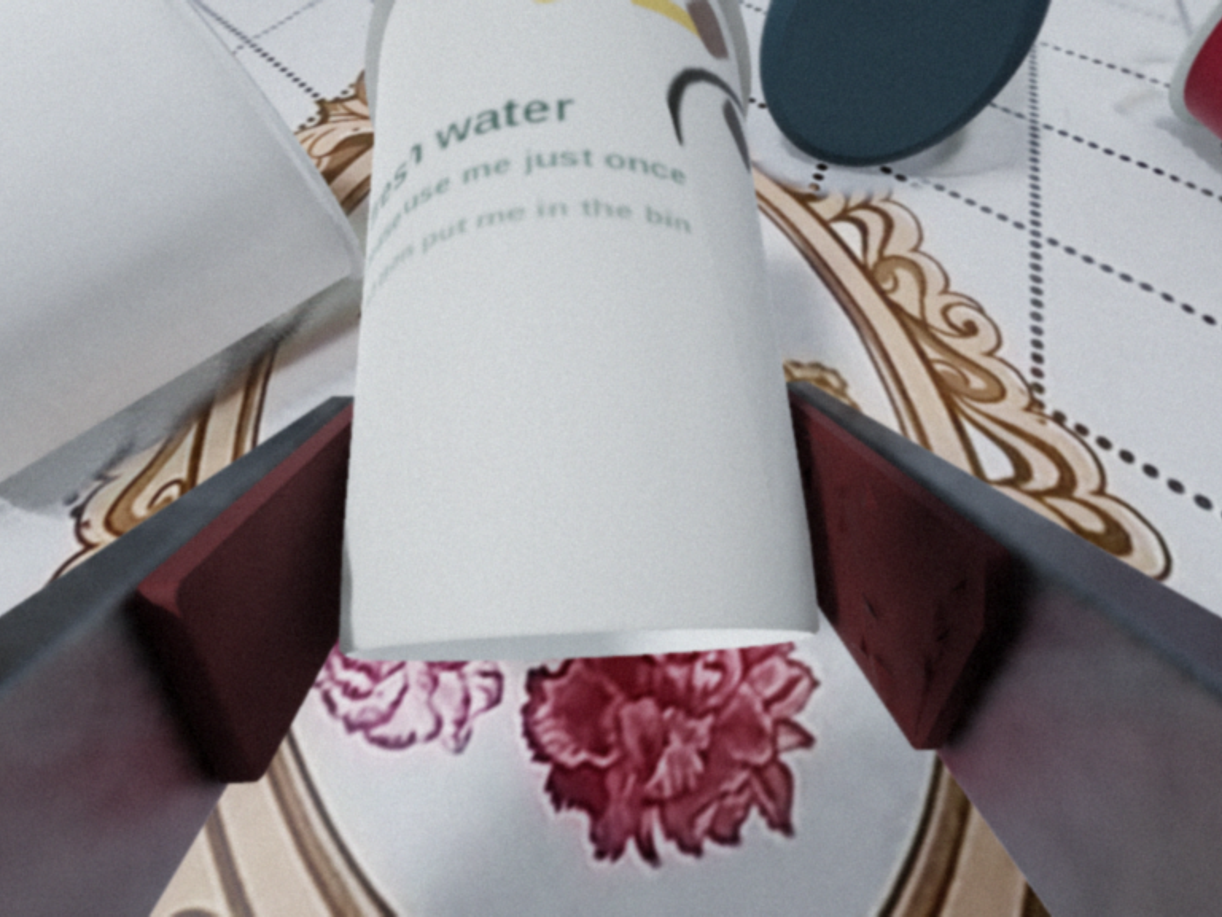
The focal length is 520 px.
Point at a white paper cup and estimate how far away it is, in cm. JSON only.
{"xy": [583, 472], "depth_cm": 4.1}
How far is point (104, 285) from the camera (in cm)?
8.6
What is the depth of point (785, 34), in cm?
13.6
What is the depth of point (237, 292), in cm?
10.1
